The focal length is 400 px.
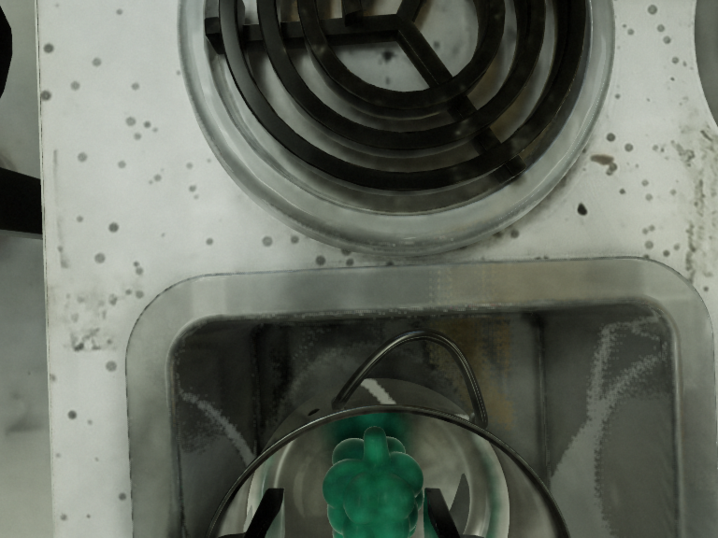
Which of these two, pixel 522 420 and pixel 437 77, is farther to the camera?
pixel 522 420

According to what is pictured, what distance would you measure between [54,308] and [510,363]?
186mm

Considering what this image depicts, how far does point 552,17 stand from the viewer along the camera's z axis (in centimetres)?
12.3

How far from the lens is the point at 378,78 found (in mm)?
121

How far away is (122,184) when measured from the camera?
0.411ft

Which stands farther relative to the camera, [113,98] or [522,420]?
[522,420]

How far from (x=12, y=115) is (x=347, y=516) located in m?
0.865

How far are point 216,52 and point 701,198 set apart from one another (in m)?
0.161

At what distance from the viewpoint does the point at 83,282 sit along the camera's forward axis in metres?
0.125

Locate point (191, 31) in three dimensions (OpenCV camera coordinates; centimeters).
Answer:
(-4.8, -6.8, 11.4)

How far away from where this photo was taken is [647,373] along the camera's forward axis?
0.445 ft

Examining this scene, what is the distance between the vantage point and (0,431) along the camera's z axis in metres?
0.678

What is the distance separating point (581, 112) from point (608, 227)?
0.126 ft

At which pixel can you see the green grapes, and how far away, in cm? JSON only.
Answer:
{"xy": [361, 497], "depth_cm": 14.9}

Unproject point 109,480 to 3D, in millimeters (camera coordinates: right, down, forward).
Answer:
(-78, 66, 125)

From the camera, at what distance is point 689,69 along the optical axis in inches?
5.11

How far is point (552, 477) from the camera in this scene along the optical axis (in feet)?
0.620
